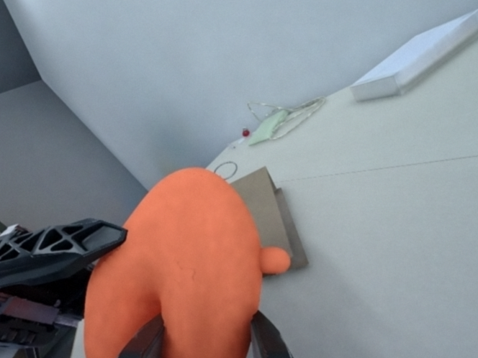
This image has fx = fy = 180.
The forward offset of the white box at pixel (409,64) from the gripper's fingertips along the gripper's pointing direction is nine inches.
To be in line with the white box, the fingertips should slide twelve inches right.
